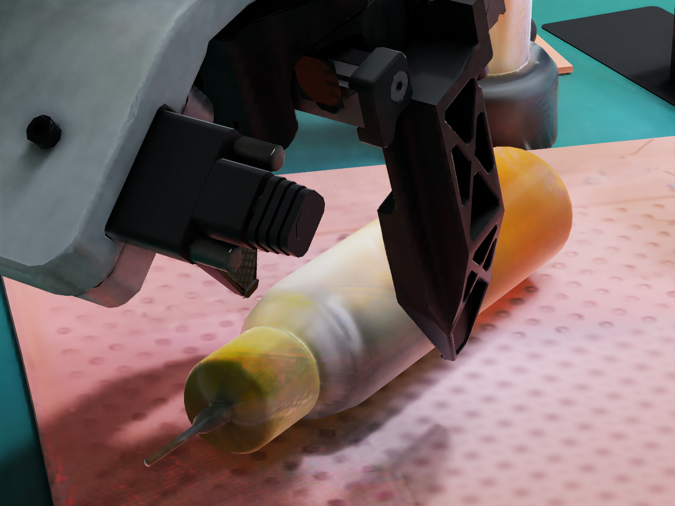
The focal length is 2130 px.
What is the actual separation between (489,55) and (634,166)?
0.19m

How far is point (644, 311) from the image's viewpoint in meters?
0.50

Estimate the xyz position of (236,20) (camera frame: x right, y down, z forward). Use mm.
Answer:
(-18, -41, 378)

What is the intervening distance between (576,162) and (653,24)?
126 millimetres

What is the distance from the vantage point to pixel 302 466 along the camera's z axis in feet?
1.45

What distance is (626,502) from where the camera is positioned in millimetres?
429

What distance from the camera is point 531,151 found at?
59.1 centimetres

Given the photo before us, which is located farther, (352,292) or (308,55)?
(352,292)

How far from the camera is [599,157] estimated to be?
0.59 metres

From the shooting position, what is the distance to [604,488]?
17.07 inches

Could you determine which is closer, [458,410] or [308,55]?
[308,55]

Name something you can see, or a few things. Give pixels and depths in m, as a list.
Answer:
- bottle (330, 359): 0.441 m

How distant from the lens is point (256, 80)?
0.38 meters

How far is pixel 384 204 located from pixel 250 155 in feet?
0.24

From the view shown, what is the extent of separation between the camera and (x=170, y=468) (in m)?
0.44

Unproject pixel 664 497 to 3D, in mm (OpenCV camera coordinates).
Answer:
(66, 50, 431)

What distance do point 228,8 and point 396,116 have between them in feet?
0.14
